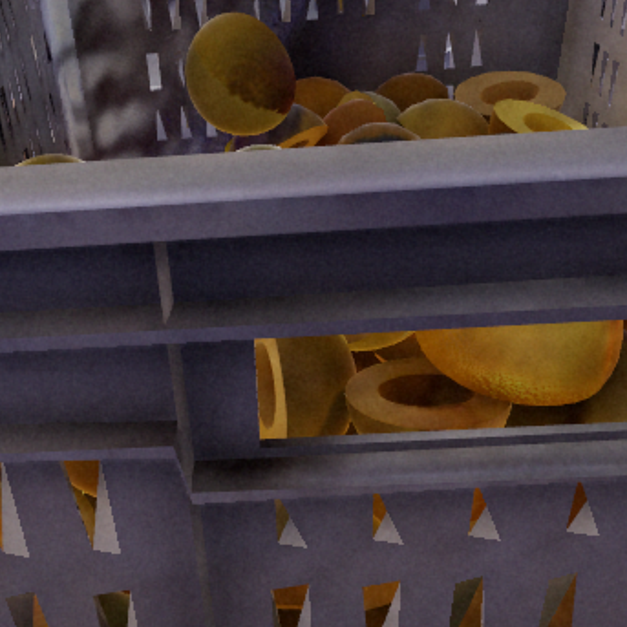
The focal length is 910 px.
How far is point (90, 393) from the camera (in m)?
0.15
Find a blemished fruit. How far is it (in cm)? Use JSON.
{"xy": [245, 52], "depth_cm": 34.2}
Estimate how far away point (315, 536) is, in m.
0.17
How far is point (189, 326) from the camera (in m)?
0.13
